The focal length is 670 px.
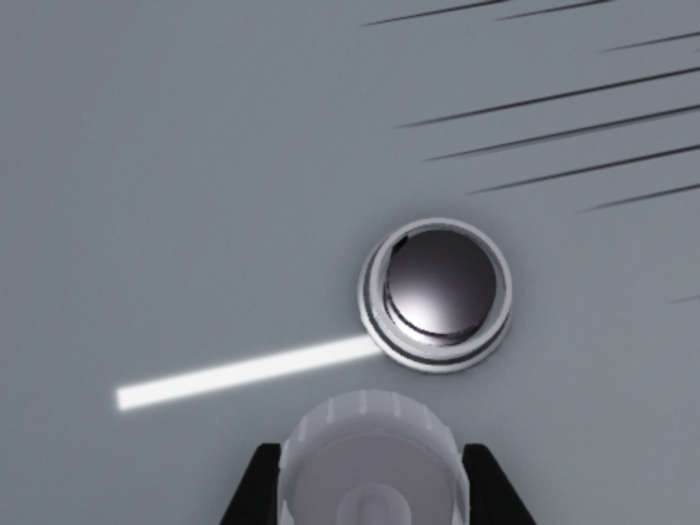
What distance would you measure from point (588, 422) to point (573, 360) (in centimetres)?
1.1

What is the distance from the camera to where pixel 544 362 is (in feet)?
0.42

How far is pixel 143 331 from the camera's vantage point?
0.416 ft

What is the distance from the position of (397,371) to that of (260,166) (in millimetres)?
49

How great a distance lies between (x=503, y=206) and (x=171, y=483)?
82mm

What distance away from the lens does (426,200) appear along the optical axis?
0.14 m

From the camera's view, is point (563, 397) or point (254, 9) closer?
point (563, 397)

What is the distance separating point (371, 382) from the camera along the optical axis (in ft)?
0.41

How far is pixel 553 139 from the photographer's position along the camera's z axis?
0.14m

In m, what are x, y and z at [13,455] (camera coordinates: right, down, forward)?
(-0.060, 0.035, 0.120)

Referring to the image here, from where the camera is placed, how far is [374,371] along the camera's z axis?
0.412 feet

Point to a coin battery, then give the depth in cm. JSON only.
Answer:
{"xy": [454, 298], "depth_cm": 12.1}

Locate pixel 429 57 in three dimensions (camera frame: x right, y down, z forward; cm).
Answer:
(1.7, -4.4, 14.5)

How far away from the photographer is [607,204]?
5.37 inches

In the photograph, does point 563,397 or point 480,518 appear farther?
point 563,397

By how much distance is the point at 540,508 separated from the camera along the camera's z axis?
11.9 centimetres

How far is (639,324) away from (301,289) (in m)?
0.07
